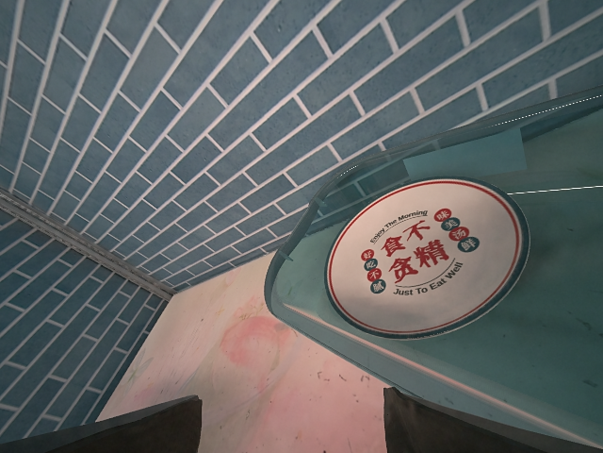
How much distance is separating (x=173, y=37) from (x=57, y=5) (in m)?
0.149

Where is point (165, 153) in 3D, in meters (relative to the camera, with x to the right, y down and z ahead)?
(-0.243, -0.130, 0.418)

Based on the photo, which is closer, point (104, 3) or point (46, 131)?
point (104, 3)

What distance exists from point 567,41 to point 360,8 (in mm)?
218

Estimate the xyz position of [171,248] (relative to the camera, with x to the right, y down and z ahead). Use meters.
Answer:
(-0.346, 0.059, 0.626)

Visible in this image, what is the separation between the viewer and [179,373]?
43.4 centimetres

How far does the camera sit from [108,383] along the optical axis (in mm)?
601

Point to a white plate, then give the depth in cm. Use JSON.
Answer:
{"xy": [444, 259], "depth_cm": 22.8}

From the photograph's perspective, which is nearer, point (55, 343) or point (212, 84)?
point (212, 84)

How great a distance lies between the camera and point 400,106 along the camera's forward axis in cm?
30.8

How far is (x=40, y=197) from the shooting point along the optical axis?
565 millimetres

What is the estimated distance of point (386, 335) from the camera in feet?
0.639

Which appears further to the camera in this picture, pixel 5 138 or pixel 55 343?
pixel 55 343

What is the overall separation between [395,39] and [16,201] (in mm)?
872

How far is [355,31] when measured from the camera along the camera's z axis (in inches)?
10.39

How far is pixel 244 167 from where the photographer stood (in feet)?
1.349

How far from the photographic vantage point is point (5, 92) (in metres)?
0.389

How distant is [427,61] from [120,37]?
387 mm
